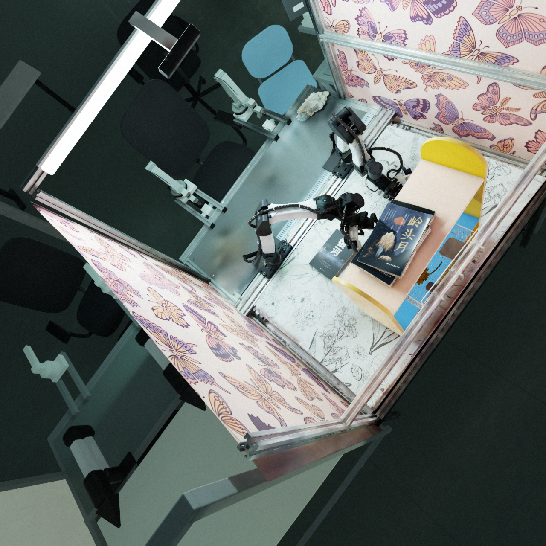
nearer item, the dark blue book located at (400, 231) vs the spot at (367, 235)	The dark blue book located at (400, 231).
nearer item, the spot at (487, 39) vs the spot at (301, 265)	The spot at (487, 39).
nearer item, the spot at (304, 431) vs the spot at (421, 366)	The spot at (304, 431).
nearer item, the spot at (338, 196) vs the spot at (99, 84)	The spot at (99, 84).
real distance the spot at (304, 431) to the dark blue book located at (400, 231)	0.64 meters.
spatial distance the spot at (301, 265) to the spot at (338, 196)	0.38 meters.
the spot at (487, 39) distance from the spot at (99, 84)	1.22 meters.
